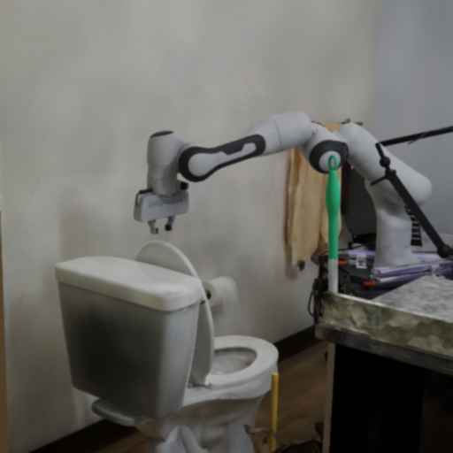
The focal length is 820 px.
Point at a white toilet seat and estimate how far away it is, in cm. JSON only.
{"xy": [265, 349], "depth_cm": 286.2}
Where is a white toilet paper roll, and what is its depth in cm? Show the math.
Pixel: (225, 294)
Edges: (216, 277), (225, 305)
Size in pixels = √((225 − 216)² + (305 − 277)²) = 29 px
Actual size ≈ 11.8 cm
Distance = focal length × actual size ÷ size in pixels = 820 × 11.8 ÷ 29 = 333.7 cm
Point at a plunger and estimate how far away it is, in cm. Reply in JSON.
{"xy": [275, 388], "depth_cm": 247.5}
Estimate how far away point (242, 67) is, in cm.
336.5
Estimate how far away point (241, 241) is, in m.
3.54
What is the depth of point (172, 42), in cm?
301.7
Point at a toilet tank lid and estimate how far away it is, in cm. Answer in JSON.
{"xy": [83, 273], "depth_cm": 237.1}
